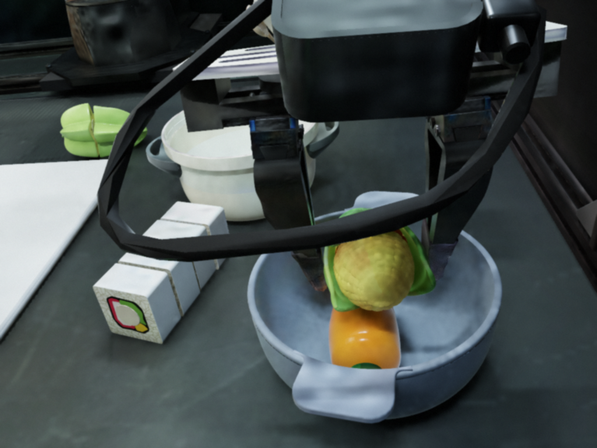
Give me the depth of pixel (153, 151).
0.421 meters from the camera.
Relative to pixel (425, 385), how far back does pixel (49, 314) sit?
It's 0.125 meters deeper.
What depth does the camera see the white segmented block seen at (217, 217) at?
About 0.353 meters from the camera.
